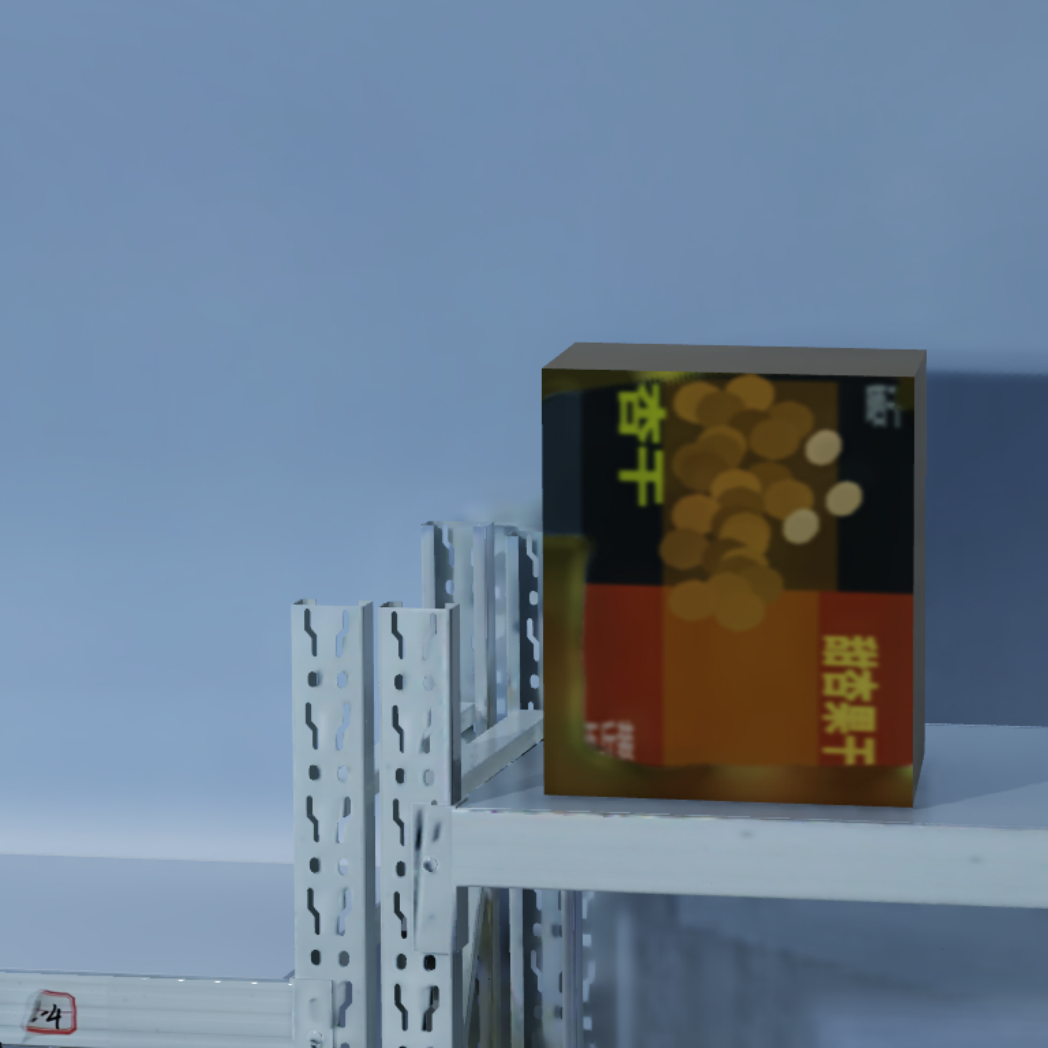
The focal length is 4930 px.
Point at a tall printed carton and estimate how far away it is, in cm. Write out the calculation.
Position in the image: (687, 490)
Edges: (732, 800), (734, 345)
Apparent span = √((734 − 732)² + (800 − 345)²) = 455 px
True span ≈ 29.7 cm
Depth = focal length × true span / apparent span = 4930 × 29.7 / 455 = 321.8 cm
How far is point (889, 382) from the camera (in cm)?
307.2
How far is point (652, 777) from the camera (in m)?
3.136
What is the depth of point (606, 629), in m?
3.131
